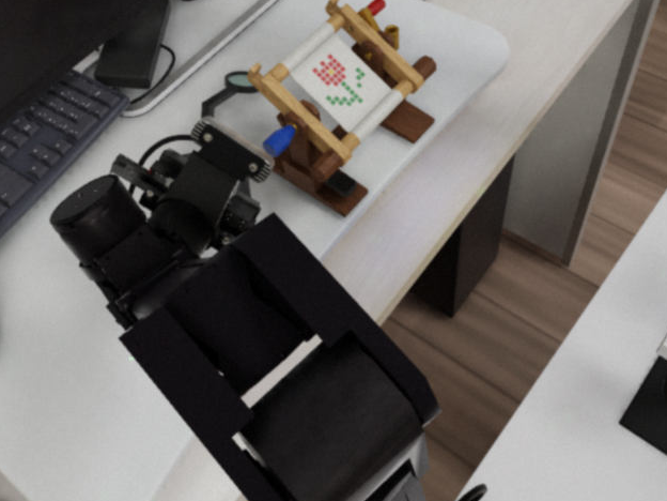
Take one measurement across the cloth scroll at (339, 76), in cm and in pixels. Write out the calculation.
True size ≈ 11.4 cm
Endpoints: (303, 41), (383, 119)
Apparent size = sqrt((383 - 303)^2 + (119 - 41)^2) = 112 px
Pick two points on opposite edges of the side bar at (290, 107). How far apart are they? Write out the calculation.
True size ≈ 13.2 cm
Endpoints: (250, 68), (347, 162)
Apparent size = sqrt((347 - 250)^2 + (162 - 68)^2) = 135 px
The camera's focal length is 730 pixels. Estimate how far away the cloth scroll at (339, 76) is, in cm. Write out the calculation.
Distance from the camera = focal length * true size / apparent size = 730 * 11.4 / 112 = 74.3 cm
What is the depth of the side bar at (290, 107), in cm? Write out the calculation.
Distance from the camera = focal length * true size / apparent size = 730 * 13.2 / 135 = 71.4 cm
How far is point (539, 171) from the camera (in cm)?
142.8
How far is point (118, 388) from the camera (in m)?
0.68
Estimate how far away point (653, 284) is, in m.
0.74
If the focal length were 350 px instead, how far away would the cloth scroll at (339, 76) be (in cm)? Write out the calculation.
Distance from the camera = focal length * true size / apparent size = 350 * 11.4 / 112 = 35.6 cm
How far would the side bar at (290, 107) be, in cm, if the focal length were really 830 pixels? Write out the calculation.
Distance from the camera = focal length * true size / apparent size = 830 * 13.2 / 135 = 81.2 cm
